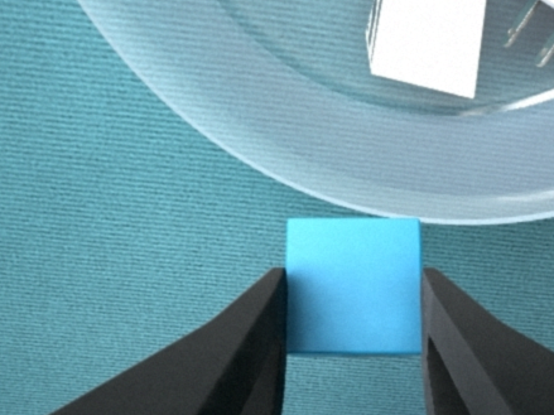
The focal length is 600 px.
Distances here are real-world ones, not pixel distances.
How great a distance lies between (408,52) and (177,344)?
0.352 feet

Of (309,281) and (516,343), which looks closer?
(516,343)

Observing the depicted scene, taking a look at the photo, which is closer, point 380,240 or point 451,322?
point 451,322

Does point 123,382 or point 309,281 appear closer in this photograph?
point 123,382

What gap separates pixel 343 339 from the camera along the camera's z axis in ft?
0.397

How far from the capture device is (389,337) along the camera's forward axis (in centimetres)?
12.0

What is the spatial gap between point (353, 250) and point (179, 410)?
69 millimetres

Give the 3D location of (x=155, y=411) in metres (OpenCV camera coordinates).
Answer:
(-0.012, 0.021, 0.064)

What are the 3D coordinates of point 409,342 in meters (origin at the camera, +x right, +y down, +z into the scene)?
(0.027, 0.028, 0.119)

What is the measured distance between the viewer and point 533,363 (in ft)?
0.230

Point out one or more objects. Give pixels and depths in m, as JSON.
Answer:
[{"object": "white prism", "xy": [409, 6], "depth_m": 0.160}, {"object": "blue block", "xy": [360, 280], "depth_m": 0.124}]

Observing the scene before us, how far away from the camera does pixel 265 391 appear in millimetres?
109

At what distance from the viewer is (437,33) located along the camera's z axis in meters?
0.159

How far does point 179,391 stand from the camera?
6.8 centimetres

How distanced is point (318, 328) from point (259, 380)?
18 mm

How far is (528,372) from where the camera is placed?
0.068 meters

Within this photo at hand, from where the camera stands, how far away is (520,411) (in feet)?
0.193

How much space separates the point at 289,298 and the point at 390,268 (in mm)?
22
